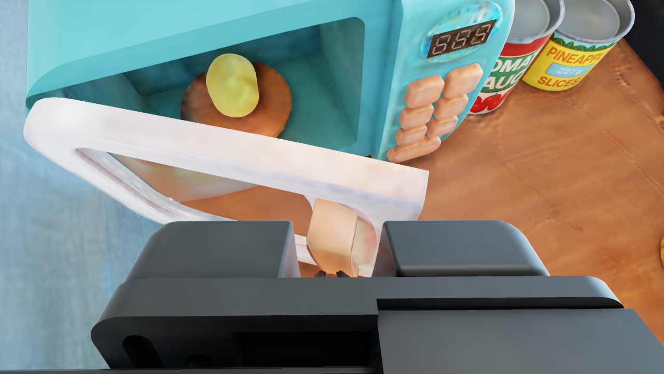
**How far should the hand move laterally to line up with point 75,320?**
left: 18.8 centimeters

**From the tips of the fingers, how far forward along the approach axis is point 75,320?**
5.5 centimeters

**Along the approach vector, what's the offset from the TCP to point 80,360?**
3.3 centimeters

**Would you say point 80,360 is left or right of the gripper?**
left

**sideways offset point 31,359 vs gripper**
left: 18.6 centimeters

**Estimate the distance between the camera and point 31,359.**
22.5 centimeters

